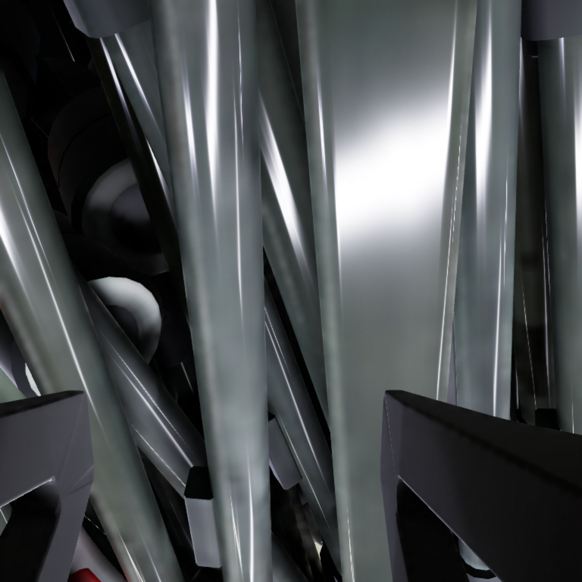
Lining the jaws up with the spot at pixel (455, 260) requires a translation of 0.039 meters to the right and 0.016 meters up.
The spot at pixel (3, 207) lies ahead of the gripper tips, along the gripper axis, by 0.048 meters.
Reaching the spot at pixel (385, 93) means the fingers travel 0.023 meters to the right, 0.047 meters up and 0.024 meters forward.
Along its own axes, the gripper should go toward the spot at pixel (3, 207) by 0.050 meters to the left and 0.024 meters up.
